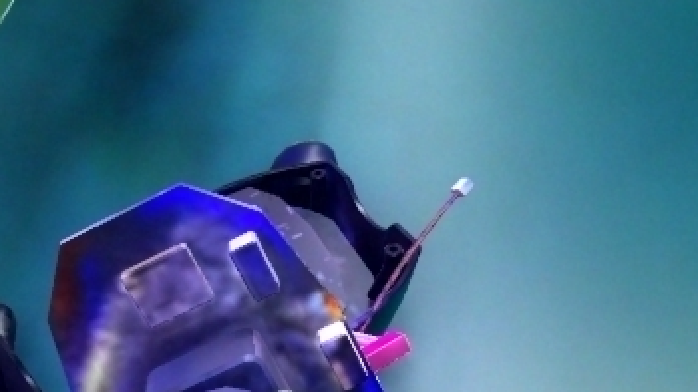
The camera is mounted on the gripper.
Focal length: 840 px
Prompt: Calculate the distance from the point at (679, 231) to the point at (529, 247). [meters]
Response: Approx. 0.050 meters.

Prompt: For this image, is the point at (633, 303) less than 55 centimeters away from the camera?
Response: Yes.

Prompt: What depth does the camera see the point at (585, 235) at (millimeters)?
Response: Approx. 307 millimeters.

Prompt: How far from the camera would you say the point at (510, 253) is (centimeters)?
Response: Approx. 30.3 centimeters.

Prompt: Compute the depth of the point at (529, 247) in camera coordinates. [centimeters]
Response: Approx. 30.4 centimeters.

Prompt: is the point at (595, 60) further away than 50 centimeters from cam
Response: No.

